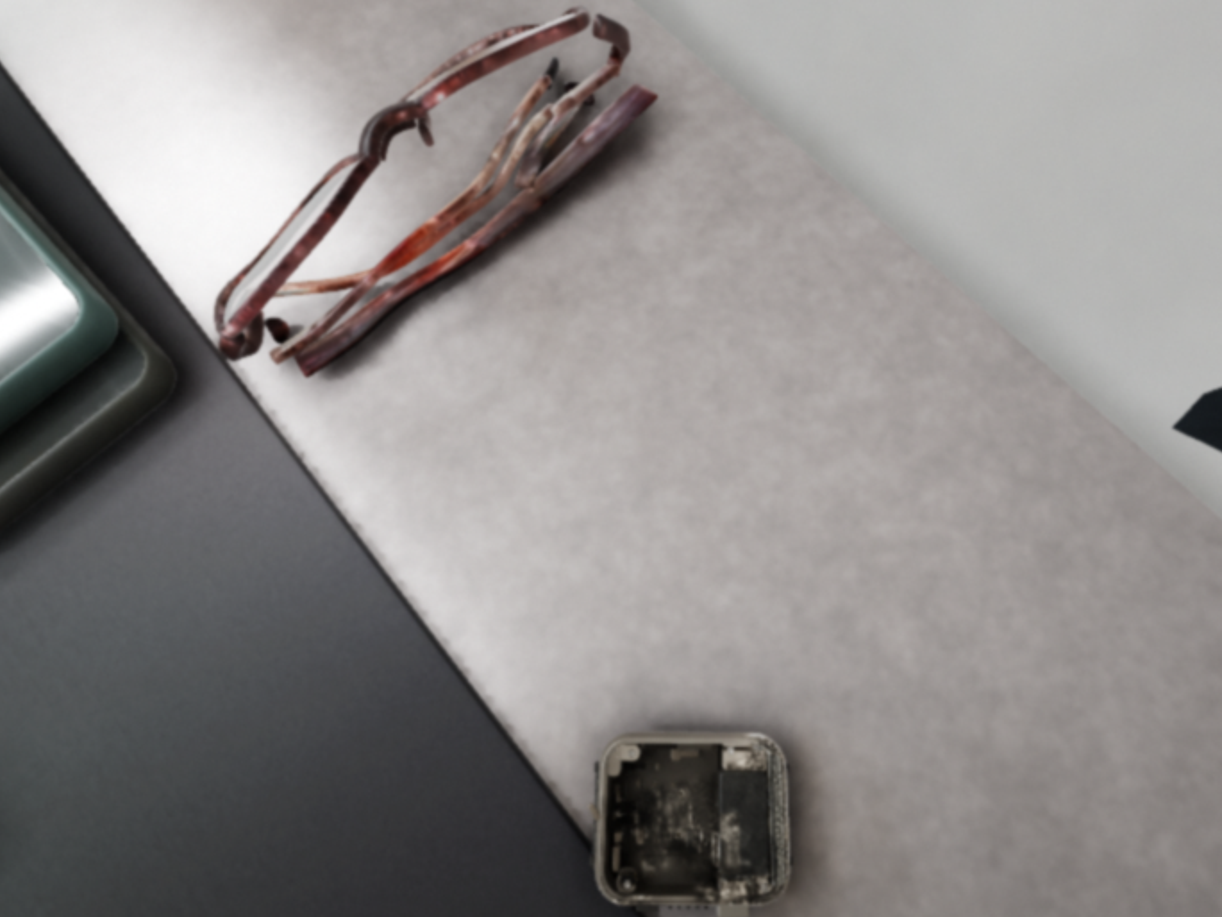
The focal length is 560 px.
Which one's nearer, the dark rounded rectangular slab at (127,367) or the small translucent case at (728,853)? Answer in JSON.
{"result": "small translucent case"}
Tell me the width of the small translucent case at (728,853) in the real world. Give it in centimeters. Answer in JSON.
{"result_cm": 4.4}
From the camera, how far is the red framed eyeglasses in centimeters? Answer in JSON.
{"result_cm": 14.5}
